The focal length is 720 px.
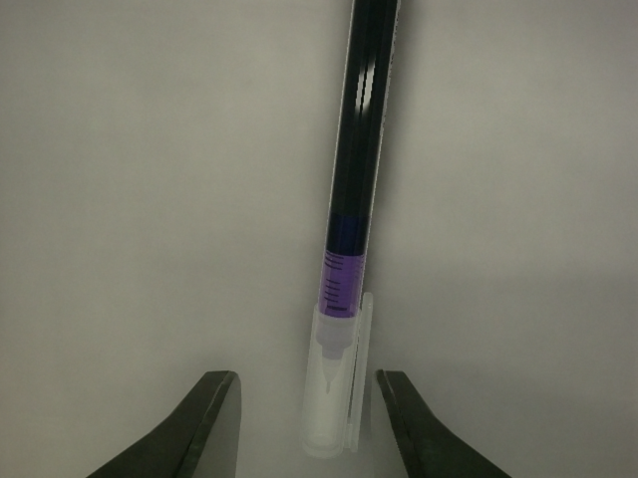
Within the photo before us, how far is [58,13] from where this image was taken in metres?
0.164

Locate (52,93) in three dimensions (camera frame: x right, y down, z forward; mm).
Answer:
(-63, -34, 169)

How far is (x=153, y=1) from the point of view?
163 millimetres

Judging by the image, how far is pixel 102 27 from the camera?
165 mm

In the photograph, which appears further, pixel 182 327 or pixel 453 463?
pixel 182 327

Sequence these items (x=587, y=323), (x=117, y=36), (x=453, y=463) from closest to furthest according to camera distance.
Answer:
(x=453, y=463)
(x=117, y=36)
(x=587, y=323)

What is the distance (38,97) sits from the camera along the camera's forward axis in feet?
0.557

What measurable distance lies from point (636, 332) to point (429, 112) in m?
0.080

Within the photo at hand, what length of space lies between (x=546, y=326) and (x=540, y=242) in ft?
0.076

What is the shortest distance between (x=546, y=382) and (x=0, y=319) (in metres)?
0.144

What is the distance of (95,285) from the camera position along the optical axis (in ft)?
0.604

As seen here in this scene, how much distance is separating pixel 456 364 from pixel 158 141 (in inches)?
3.75

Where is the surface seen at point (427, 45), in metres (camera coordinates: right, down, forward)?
(0.025, -0.044, 0.165)

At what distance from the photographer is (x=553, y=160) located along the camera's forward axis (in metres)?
0.173

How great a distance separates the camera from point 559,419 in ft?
0.638

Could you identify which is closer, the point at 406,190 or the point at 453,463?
the point at 453,463

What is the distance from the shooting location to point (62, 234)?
0.591 feet
